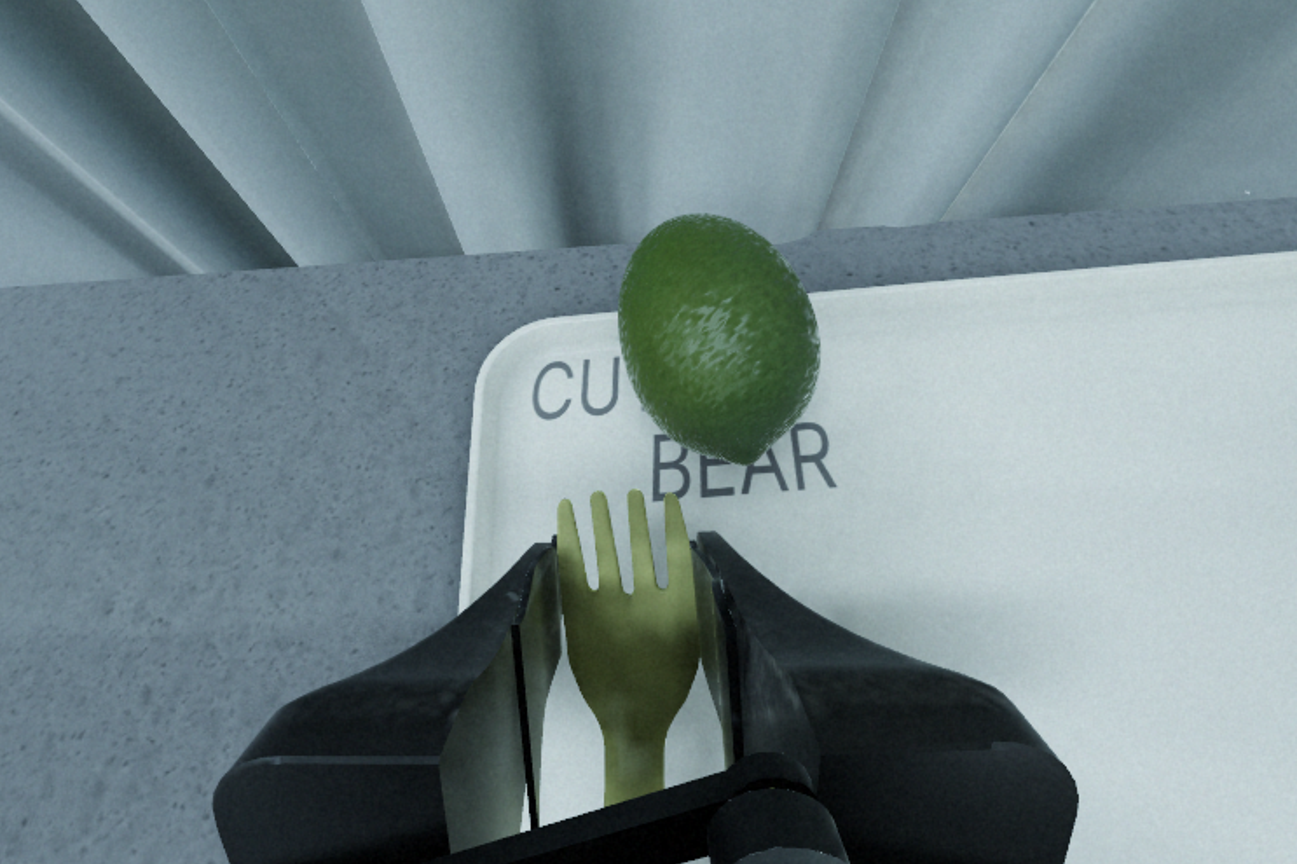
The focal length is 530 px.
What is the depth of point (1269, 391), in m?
0.191
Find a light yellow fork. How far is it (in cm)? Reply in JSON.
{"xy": [650, 660], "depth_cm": 10.4}
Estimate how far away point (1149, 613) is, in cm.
16.4
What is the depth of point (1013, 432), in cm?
19.3
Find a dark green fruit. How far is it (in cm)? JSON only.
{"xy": [704, 372], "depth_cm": 15.2}
